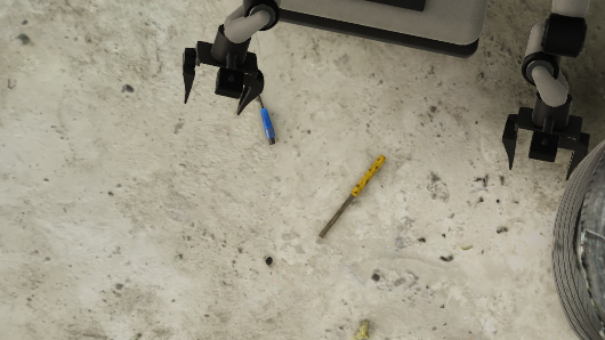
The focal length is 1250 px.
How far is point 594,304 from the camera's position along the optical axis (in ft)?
8.56

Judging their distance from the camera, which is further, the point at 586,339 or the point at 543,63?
the point at 586,339

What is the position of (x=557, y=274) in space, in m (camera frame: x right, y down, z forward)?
(0.553, 0.228, 2.768)

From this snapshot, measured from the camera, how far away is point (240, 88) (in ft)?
6.49

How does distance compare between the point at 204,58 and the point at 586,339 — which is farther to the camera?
the point at 586,339

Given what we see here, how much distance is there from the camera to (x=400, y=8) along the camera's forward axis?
107.45 inches

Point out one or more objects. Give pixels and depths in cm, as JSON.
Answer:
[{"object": "black tire", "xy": [580, 237], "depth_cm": 262.4}]

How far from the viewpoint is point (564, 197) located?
2798 millimetres

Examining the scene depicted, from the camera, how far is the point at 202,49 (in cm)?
205.4

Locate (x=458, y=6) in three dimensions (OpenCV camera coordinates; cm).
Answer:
(33.4, -35.2, 273.8)

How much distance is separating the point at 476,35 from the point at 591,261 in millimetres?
544

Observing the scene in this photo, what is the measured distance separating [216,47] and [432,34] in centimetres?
83.8

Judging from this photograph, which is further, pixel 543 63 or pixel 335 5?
pixel 335 5

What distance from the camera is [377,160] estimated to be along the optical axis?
286.0 cm

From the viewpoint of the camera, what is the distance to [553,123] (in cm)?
203.0

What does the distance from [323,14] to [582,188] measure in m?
0.66

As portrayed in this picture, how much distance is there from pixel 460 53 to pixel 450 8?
0.13 meters

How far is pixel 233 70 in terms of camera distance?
1.99 m
